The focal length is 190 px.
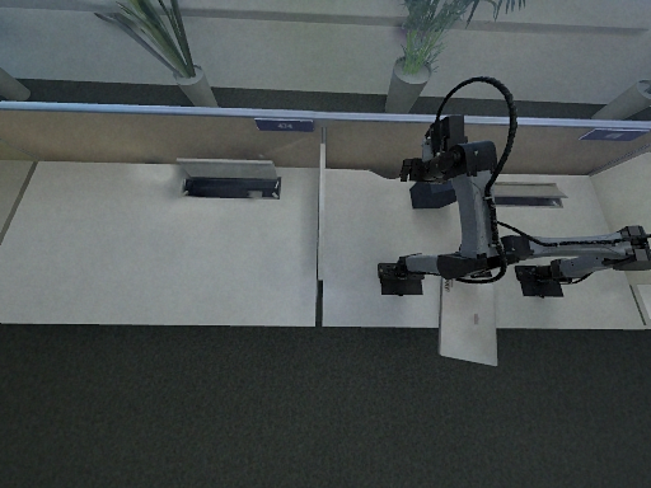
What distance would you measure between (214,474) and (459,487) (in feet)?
5.21

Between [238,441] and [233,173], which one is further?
[238,441]

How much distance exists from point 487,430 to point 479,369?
37.4cm

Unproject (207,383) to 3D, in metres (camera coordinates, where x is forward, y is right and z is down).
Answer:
(1.380, -0.834, 0.987)

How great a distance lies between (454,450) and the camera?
1313 millimetres

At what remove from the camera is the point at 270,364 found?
141.9 centimetres

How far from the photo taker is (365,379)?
4.620 feet

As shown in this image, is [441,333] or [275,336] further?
[275,336]

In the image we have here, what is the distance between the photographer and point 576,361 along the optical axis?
147.1 centimetres

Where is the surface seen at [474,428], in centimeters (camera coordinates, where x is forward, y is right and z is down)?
(134.7, 103.3, 128.0)

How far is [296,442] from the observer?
4.276 feet

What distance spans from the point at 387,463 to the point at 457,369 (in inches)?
30.93

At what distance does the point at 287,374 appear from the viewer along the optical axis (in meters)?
1.41

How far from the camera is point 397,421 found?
1.35 meters

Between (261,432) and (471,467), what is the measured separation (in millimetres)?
1415

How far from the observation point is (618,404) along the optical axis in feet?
4.61

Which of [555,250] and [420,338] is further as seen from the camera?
[420,338]
